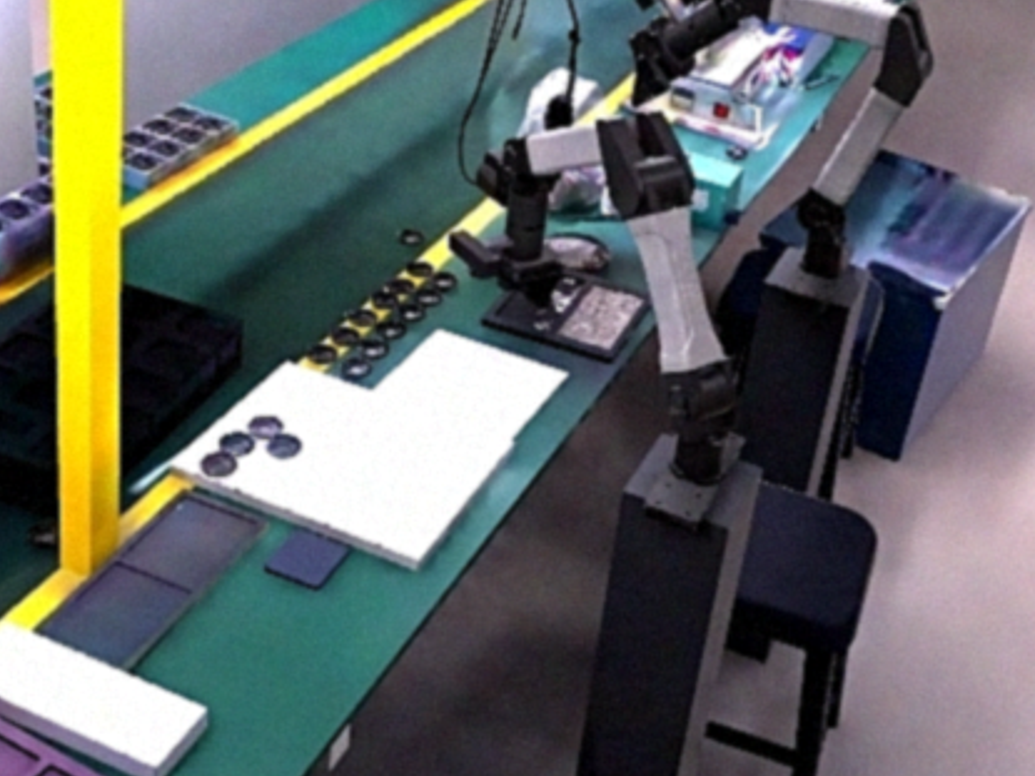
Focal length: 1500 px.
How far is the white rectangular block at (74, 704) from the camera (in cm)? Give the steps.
Actual span ≈ 8.5 cm
Edge pixels: (59, 741), (94, 660)
Span in the image = sqrt((94 - 59)^2 + (741 - 660)^2) = 88 px
Depth = focal length * actual span / span in the image = 1500 * 8.5 / 88 = 144.9 cm
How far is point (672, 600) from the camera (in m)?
1.90
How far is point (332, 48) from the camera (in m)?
2.99
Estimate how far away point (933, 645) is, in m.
2.77
